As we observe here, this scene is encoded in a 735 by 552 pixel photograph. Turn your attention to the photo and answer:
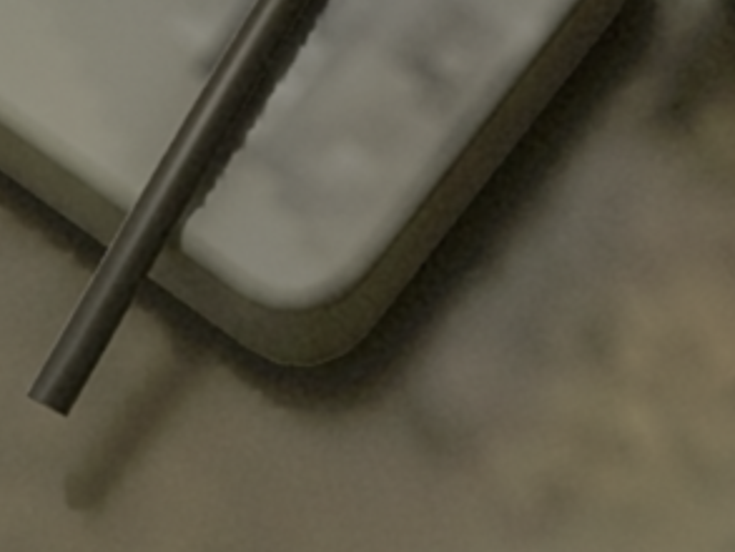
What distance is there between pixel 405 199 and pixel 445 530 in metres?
0.048

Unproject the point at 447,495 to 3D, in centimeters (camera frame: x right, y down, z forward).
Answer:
(1.1, 3.1, 54.6)

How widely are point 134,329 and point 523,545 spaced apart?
65mm

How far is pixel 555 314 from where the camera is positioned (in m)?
0.556

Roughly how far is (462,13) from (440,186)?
1.03 inches

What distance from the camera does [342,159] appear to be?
53.9 centimetres

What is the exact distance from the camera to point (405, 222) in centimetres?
53.7

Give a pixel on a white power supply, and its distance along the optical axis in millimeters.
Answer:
(307, 111), 542 millimeters

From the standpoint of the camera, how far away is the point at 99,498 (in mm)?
547

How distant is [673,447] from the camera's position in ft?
1.797

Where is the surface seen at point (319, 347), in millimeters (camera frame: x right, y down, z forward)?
(-7, 10, 546)

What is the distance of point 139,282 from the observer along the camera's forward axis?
20.95 inches

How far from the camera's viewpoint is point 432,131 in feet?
1.773

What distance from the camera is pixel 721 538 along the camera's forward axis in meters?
0.542

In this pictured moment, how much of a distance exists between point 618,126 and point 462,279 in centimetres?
3.4
